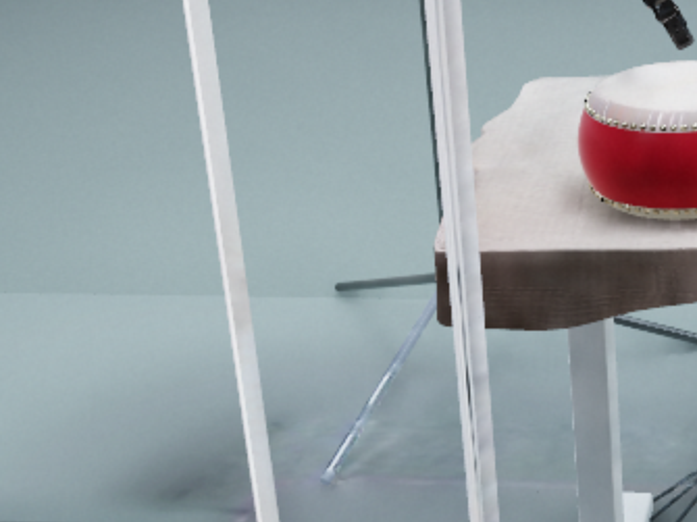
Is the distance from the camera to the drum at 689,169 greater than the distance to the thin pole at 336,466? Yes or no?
No.

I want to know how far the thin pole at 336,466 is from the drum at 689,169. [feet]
3.7 feet.

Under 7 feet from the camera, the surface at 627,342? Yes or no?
No.

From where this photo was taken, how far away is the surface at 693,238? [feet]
6.7 feet.

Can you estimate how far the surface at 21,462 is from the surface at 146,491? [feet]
0.9 feet.

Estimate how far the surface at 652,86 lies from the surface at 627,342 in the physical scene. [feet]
4.2 feet.

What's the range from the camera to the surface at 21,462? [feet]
10.4 feet.

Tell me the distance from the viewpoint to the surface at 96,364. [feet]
11.5 feet.

